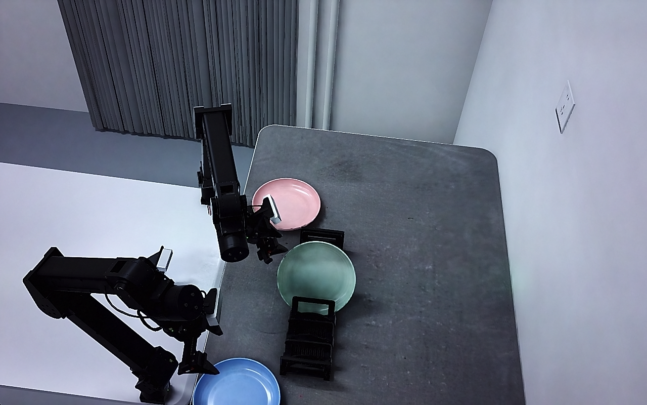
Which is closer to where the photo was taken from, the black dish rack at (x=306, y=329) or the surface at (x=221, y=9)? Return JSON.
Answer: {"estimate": "black dish rack at (x=306, y=329)"}
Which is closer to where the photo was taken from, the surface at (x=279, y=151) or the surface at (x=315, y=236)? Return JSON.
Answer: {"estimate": "surface at (x=315, y=236)"}
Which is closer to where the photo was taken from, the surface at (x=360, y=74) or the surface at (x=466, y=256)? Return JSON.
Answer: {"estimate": "surface at (x=466, y=256)"}
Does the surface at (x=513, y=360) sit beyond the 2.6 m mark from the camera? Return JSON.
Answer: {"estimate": false}
